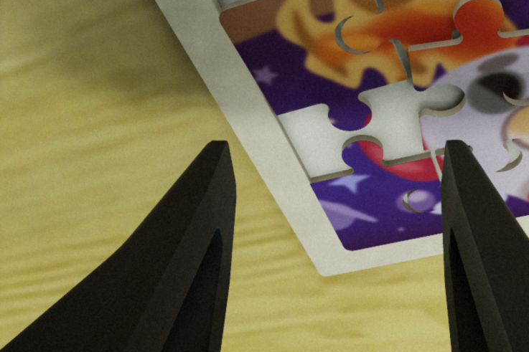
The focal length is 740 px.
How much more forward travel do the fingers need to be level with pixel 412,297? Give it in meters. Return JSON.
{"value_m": 0.03}
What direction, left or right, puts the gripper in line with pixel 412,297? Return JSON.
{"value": "right"}
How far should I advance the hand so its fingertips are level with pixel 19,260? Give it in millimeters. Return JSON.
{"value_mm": 29}
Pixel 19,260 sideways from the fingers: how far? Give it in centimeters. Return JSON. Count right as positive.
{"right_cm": -9}
